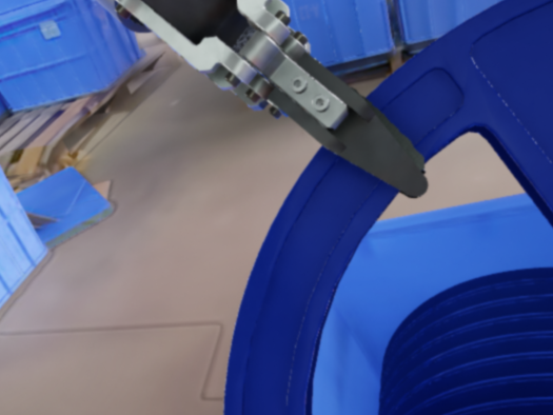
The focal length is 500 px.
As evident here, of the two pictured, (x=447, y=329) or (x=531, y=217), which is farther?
(x=447, y=329)

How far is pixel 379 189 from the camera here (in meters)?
0.176

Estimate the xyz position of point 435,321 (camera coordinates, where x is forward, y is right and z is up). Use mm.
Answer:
(473, 143, -102)

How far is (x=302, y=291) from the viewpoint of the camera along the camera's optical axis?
184 millimetres

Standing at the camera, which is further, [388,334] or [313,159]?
[388,334]

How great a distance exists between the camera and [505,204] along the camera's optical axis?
43.7 centimetres

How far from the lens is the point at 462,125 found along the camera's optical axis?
0.170 metres

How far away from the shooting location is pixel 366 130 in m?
0.169

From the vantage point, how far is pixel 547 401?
14.36 inches

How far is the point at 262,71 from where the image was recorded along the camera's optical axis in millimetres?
168

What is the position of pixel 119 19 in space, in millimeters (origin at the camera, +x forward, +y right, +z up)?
(203, -65, 79)

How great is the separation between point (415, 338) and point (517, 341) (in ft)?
0.321

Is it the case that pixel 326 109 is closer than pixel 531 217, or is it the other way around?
pixel 326 109

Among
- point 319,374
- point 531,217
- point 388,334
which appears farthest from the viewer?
point 388,334

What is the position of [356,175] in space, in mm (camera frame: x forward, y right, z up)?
(179, 28, 11)

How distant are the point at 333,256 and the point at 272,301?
2.8cm

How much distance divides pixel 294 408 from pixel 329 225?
6.5 cm

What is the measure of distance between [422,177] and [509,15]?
5.9 cm

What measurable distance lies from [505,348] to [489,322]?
2.4 cm

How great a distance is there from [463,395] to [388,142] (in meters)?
0.306

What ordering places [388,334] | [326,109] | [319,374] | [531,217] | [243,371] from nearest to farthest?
[326,109]
[243,371]
[531,217]
[319,374]
[388,334]

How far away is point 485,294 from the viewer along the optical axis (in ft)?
1.515

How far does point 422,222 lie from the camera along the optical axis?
46.3cm
